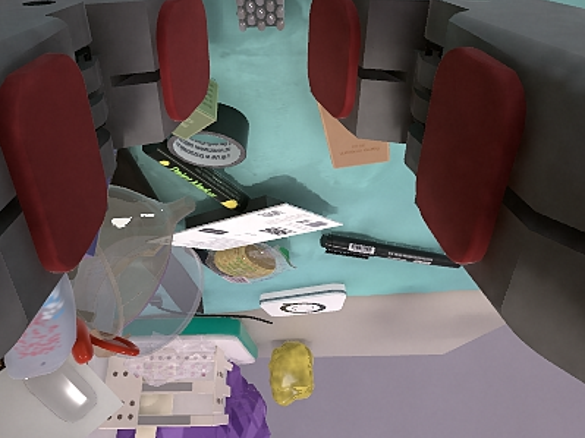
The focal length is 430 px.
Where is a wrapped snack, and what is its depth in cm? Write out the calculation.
Location: (223, 264)
Opposite edges: (209, 269), (288, 257)
Span in the image = sqrt((288 - 209)^2 + (269 - 257)^2) = 80 px
Actual span: about 6.4 cm
Depth = focal length * actual span / span in the image = 430 * 6.4 / 80 = 34.4 cm
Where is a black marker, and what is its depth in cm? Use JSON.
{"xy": [346, 242], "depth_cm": 33.6}
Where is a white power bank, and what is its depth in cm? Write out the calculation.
Location: (323, 298)
Opposite edges: (261, 305), (345, 295)
Span in the image = sqrt((345 - 261)^2 + (305 - 295)^2) = 85 px
Actual span: about 9.8 cm
Depth = focal length * actual span / span in the image = 430 * 9.8 / 85 = 49.6 cm
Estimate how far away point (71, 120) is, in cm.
6.4
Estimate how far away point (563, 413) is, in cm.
150.4
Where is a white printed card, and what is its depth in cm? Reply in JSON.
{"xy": [258, 216], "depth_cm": 25.5}
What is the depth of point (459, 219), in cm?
6.4
